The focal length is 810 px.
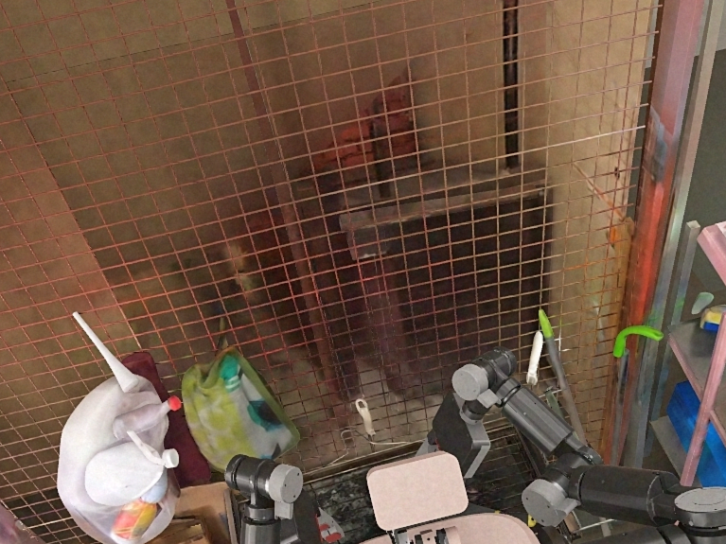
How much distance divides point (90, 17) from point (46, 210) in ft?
1.949

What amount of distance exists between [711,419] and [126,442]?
1.474 m

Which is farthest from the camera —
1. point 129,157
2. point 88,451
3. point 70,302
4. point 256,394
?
point 70,302

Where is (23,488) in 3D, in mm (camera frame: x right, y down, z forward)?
(-1247, 795, 2930)

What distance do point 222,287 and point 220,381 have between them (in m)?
0.724

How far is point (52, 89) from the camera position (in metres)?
2.034

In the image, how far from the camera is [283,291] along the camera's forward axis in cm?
267.2

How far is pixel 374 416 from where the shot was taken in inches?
118.67

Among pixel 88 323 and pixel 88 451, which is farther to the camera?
pixel 88 323

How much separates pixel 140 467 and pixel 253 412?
382mm

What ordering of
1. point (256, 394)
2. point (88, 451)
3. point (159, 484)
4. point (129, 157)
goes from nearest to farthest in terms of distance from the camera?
point (88, 451)
point (159, 484)
point (256, 394)
point (129, 157)

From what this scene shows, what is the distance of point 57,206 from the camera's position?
226.8 cm

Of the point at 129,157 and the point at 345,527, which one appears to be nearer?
the point at 345,527

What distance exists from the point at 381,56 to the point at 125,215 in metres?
0.865

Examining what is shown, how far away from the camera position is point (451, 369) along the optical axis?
2909 millimetres

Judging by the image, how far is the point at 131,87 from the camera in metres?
2.071

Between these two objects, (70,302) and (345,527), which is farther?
(70,302)

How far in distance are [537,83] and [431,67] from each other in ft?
1.088

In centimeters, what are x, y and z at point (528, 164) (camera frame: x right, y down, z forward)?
(50.2, -32.6, 247.6)

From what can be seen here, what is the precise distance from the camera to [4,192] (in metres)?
2.194

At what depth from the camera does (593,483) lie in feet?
4.016

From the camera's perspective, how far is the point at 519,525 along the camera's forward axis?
1059 millimetres

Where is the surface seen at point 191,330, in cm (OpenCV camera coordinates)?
(-57.4, 19.7, 270.3)
